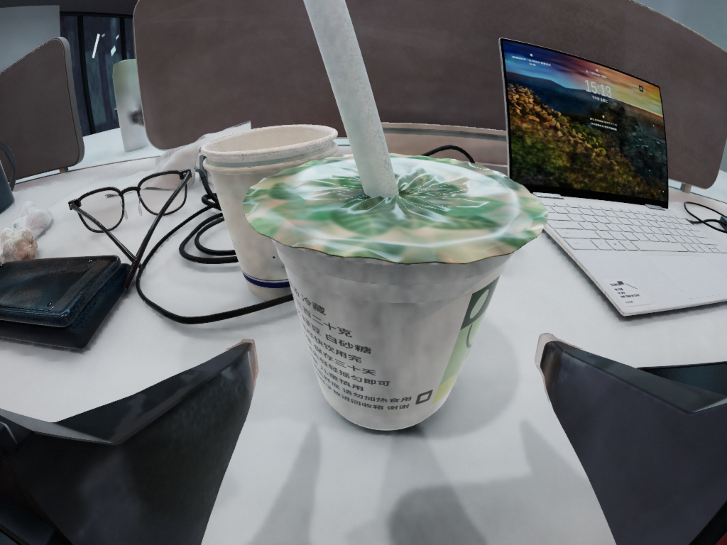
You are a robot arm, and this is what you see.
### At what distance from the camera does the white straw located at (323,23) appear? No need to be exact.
Depth: 7 cm.

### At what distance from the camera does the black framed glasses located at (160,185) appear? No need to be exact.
Depth: 31 cm.

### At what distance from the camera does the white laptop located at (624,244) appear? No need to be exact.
Depth: 26 cm.

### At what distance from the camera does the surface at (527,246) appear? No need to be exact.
Depth: 27 cm.

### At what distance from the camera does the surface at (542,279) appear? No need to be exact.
Depth: 23 cm.

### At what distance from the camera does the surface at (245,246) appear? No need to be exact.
Depth: 18 cm.

